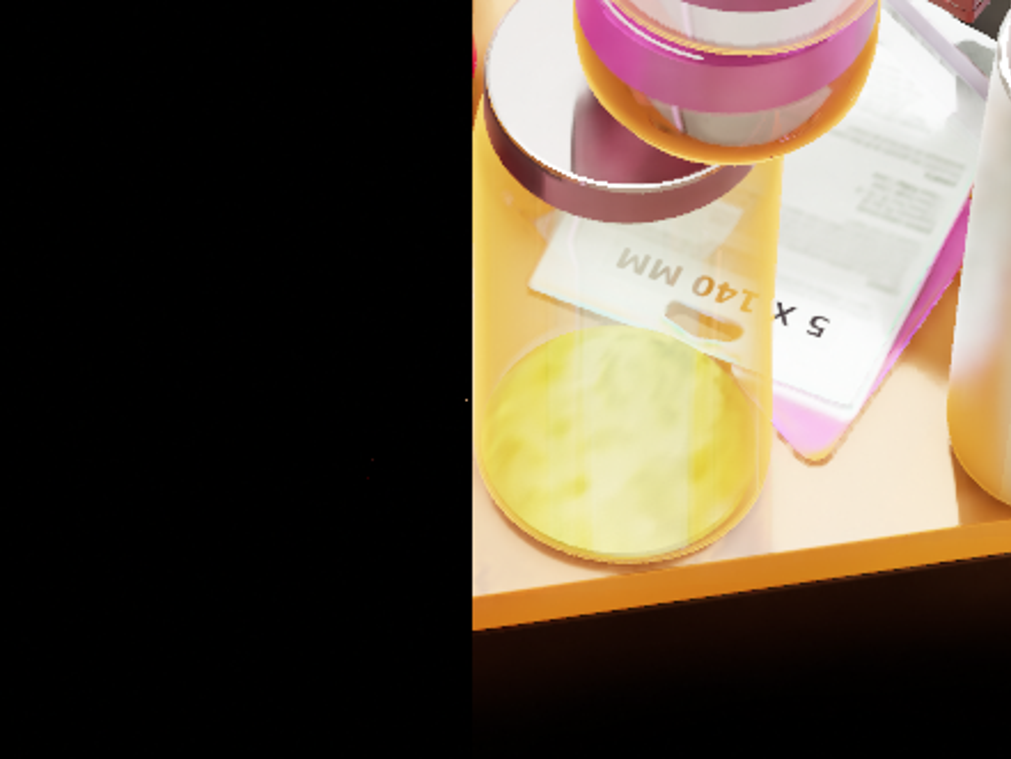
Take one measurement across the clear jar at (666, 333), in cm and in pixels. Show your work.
Real span: about 9.6 cm
Endpoints: (475, 325), (774, 338)
Apparent span = sqrt((774 - 475)^2 + (338 - 325)^2) = 299 px
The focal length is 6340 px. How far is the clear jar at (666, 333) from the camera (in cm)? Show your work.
Distance = focal length * real span / apparent span = 6340 * 9.6 / 299 = 203.6 cm
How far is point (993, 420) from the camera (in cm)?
207.9
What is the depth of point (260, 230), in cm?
160.6
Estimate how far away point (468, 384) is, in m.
1.68
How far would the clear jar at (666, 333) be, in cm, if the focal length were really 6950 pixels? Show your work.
Distance = focal length * real span / apparent span = 6950 * 9.6 / 299 = 223.1 cm
